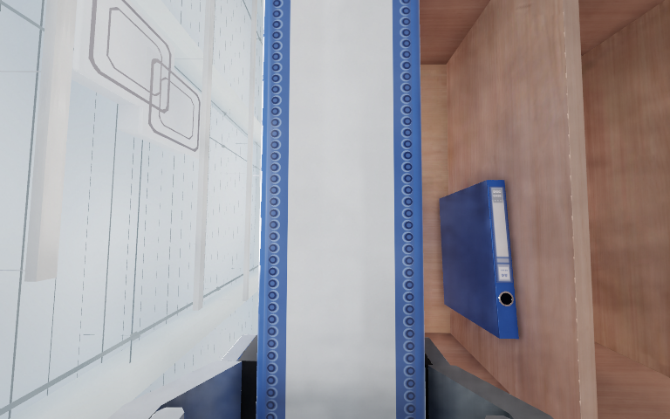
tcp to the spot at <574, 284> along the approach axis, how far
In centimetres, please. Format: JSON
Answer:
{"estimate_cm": 25.5}
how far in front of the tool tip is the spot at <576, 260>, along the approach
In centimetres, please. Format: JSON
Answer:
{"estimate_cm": 25.4}
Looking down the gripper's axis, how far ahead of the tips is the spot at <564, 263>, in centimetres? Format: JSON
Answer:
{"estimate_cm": 26.8}
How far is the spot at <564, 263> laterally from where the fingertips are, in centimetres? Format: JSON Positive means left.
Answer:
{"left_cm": -35.1}
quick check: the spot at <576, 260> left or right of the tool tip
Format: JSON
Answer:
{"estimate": "right"}
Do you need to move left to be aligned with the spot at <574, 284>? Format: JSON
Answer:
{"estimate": false}
